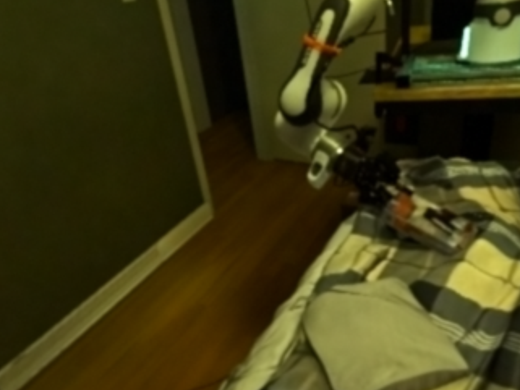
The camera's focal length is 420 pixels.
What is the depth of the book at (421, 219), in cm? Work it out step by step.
Actual size ~ 16.5 cm
Edge pixels: (390, 202), (468, 244)
Apparent size = sqrt((468 - 390)**2 + (244 - 202)**2) = 89 px
Distance = focal length * actual size / apparent size = 420 * 16.5 / 89 = 77.9 cm
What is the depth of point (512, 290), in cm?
71.0
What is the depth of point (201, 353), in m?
1.56
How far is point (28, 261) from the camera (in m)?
1.52
